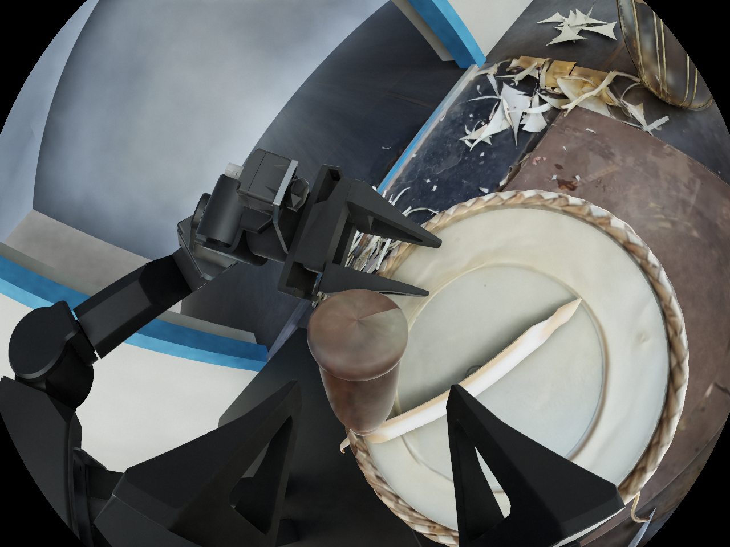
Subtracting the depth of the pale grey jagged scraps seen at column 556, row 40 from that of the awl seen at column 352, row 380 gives -390 millimetres.
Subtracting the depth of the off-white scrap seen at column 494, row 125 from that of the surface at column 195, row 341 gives 182 millimetres.
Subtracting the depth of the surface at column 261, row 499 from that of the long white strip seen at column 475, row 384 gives 89 millimetres.
